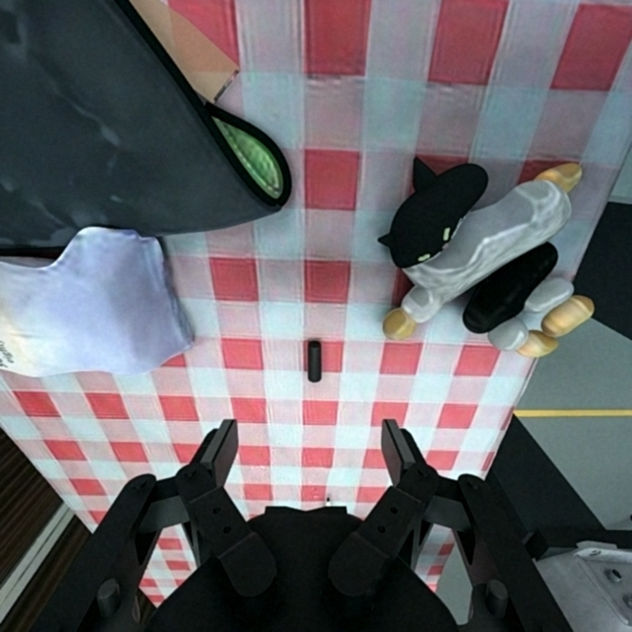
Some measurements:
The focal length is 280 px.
**Report the point-to-point distance between the light purple package seen at column 99, row 290 and the spot at pixel column 13, row 29. Give it in centimeters. Just the number.**
15.6

**distance the black cylinder seen at column 316, row 345 and the spot at pixel column 56, row 480
Give it in centimeters. Just the number.**
43.1

**camera to the light purple package seen at column 99, row 290 distance pls
Give it in centimeters. Just the number.**
20.5

**Can you tell how far the black cylinder seen at column 316, row 345 is from the camera, in centimeters? Just the number.**
27.4

